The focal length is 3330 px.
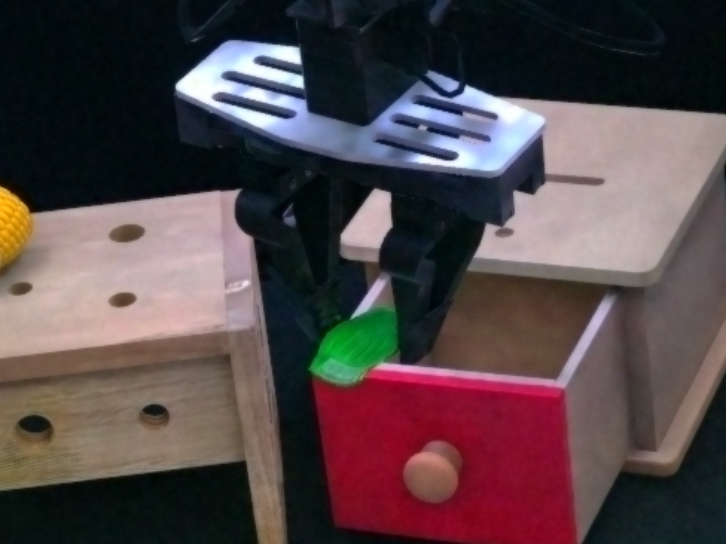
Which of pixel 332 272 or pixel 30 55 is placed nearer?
pixel 332 272

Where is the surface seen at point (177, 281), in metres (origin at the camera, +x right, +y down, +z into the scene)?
(-0.081, 0.004, 1.463)

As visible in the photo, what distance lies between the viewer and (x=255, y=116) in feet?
4.28

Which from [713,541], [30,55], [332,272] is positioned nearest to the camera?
[332,272]

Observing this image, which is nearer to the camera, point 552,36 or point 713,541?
point 713,541

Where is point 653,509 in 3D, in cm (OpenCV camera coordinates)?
(13.1, 10.7, 149.9)

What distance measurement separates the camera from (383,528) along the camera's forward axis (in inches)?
58.41

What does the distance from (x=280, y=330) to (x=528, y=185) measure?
40.4 centimetres

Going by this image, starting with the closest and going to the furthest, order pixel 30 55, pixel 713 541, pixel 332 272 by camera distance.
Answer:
pixel 332 272
pixel 713 541
pixel 30 55

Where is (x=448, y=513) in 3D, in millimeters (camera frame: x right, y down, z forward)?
(38, 107, 1466)

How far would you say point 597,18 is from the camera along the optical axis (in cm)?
171.8

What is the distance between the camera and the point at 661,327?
1510 mm

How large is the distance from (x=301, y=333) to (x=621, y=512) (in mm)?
235

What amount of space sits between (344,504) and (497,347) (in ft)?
0.41

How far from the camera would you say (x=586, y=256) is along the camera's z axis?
4.858 feet

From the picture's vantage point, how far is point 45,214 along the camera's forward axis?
1.53 m

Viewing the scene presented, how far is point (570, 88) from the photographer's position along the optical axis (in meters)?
1.73

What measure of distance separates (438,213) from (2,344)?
0.24 m

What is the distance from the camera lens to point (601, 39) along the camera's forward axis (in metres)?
1.33

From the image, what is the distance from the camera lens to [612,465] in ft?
4.91

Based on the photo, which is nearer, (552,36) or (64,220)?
(64,220)

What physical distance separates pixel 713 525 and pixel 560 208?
6.34 inches

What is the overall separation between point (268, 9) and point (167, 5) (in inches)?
2.05
